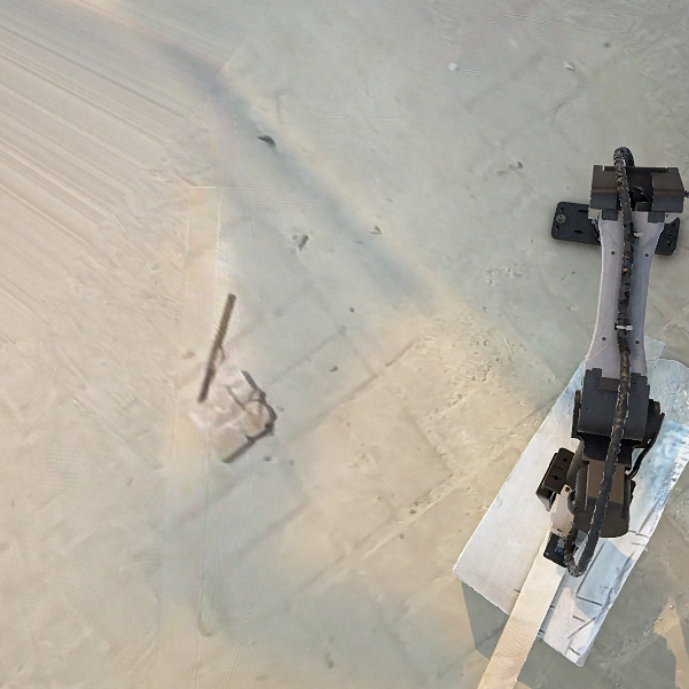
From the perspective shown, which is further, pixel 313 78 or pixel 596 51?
pixel 313 78

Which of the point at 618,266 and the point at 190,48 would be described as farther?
the point at 190,48

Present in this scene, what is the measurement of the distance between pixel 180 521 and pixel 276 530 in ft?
0.58

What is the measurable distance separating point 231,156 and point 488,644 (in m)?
1.03

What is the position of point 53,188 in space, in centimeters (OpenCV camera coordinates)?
(-65.6, -35.3, 150.5)

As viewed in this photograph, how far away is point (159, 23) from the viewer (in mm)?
1588

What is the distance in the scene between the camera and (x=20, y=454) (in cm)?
130.0

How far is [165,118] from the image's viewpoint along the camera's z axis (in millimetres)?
1481

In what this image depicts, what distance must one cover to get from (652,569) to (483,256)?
1.829 ft

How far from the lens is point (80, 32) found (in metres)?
1.66

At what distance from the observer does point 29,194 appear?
1.52 m

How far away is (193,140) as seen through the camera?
4.718 ft

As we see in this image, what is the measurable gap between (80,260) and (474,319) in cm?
83.9

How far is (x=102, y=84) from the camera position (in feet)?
5.16

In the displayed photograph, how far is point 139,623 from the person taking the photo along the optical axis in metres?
1.13

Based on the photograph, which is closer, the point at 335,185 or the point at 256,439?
the point at 256,439

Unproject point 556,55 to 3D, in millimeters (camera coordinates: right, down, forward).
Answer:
(413, -562, 1255)
